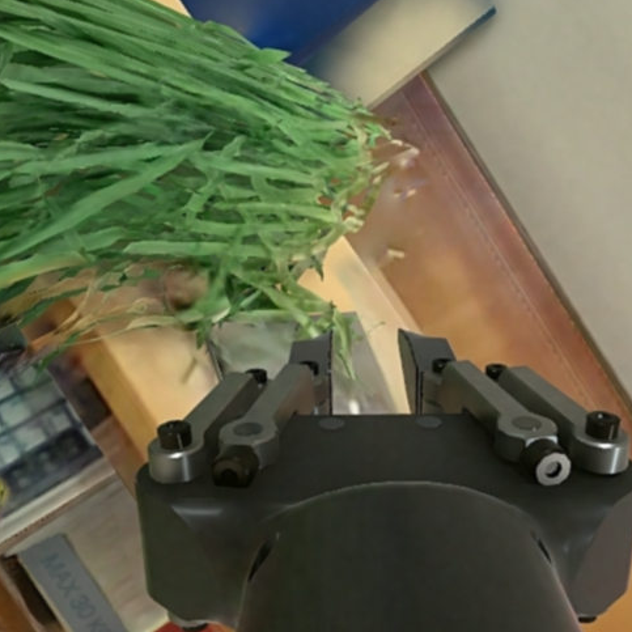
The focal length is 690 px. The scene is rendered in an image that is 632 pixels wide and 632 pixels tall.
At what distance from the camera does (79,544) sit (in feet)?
1.375

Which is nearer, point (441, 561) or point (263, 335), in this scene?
point (441, 561)

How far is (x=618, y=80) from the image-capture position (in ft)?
2.112

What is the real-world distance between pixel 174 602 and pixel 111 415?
7.21 inches

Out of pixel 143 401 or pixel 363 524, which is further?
pixel 143 401

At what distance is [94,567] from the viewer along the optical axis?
16.51 inches

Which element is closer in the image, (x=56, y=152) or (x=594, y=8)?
(x=56, y=152)

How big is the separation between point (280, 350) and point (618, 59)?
1.529 feet

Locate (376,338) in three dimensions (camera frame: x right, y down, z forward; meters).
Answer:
(0.050, 0.019, 0.562)

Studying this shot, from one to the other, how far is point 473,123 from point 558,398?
614mm

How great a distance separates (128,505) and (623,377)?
48.3cm

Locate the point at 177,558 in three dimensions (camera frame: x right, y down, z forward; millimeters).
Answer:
(-24, 42, 118)

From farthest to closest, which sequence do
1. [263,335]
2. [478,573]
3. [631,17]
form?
[631,17]
[263,335]
[478,573]

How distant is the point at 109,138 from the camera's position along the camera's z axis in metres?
0.282

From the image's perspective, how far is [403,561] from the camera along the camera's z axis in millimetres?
79

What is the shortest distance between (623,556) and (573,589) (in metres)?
0.016

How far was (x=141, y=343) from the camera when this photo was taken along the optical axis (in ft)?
1.026

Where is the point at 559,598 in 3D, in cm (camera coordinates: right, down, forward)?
(3.0, 3.5, 8.3)

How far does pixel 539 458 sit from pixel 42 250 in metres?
0.198

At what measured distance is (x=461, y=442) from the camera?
134mm

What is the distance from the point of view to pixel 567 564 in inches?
4.24

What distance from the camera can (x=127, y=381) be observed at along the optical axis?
291mm

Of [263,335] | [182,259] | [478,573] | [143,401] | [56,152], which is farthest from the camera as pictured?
[263,335]
